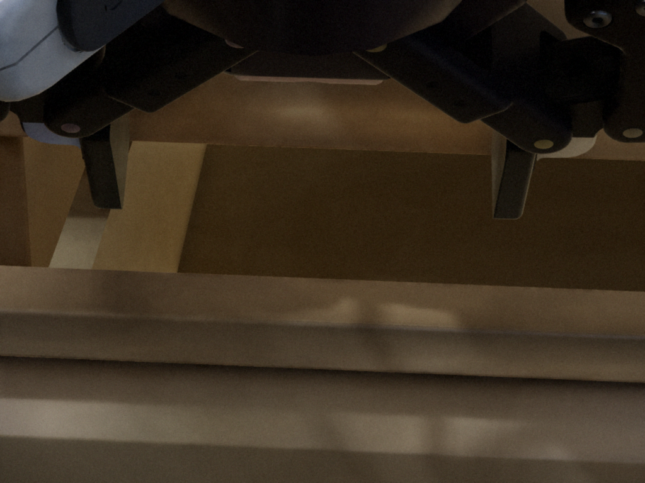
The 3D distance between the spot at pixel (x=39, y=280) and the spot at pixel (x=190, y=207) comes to 29.2 cm.
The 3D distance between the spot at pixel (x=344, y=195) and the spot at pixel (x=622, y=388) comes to 31.4 cm.
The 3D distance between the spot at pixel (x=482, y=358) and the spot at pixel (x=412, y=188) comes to 33.0 cm.
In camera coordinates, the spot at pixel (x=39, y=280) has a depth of 38.2 cm.
